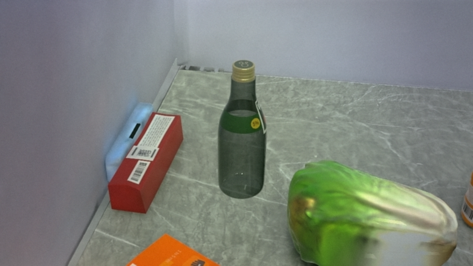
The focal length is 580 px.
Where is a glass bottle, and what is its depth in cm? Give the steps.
Location: (244, 168)
Edge pixels: (217, 137), (266, 137)
Apparent span = 266 - 217 = 49 px
Physical span ≈ 6.4 cm
Distance = focal length · physical span / apparent span = 580 · 6.4 / 49 = 75.8 cm
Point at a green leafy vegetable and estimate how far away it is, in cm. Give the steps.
Location: (346, 209)
Edge pixels: (286, 212), (454, 212)
Apparent span = 454 - 286 = 168 px
Physical span ≈ 18.2 cm
Distance = focal length · physical span / apparent span = 580 · 18.2 / 168 = 62.8 cm
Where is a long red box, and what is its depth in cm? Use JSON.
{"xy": [123, 189], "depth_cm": 74.5}
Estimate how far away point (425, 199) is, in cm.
63.3
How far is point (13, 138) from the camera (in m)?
0.545
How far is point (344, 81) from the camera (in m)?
1.122
